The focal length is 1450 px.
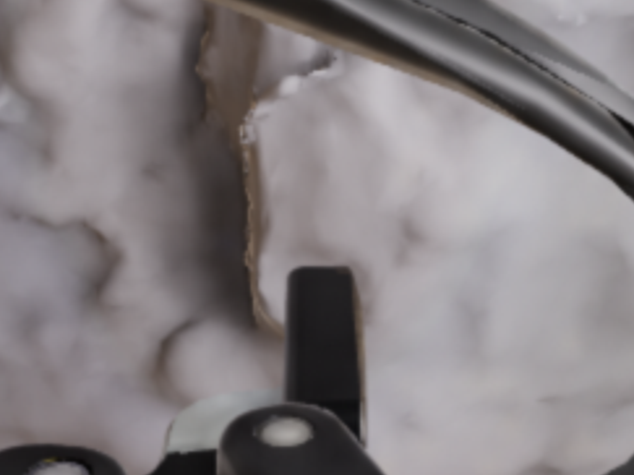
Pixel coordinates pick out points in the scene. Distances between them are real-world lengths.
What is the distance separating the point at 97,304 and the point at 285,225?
0.060 m

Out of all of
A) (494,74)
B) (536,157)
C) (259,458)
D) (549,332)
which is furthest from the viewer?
(549,332)

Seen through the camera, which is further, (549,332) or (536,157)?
(549,332)

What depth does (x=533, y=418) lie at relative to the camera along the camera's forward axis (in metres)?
0.287

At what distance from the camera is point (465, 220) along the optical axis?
0.253 meters

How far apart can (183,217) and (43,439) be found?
0.061 metres

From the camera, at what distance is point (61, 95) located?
11.10 inches

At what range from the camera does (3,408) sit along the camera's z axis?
0.313 metres

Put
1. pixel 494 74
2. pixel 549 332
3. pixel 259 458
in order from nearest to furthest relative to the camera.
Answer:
1. pixel 494 74
2. pixel 259 458
3. pixel 549 332

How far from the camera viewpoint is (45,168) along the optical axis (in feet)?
0.967

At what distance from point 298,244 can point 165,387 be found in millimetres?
53

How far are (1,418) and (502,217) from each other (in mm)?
122

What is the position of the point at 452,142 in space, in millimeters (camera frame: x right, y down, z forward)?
(23, -16, 250)

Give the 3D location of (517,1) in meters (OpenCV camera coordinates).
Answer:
(0.032, -0.038, 0.233)

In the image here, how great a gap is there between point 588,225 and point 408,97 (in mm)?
45

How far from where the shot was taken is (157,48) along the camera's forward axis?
277mm

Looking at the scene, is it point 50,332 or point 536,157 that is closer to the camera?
point 536,157

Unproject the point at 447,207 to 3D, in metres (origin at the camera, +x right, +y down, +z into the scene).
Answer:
(0.023, -0.005, 0.251)

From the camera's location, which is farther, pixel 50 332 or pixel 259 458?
pixel 50 332

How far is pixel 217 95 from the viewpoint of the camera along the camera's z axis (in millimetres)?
275

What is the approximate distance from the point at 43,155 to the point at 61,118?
11 mm

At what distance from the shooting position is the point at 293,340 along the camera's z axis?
5.86 inches

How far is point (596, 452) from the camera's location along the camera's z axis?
28.7 centimetres
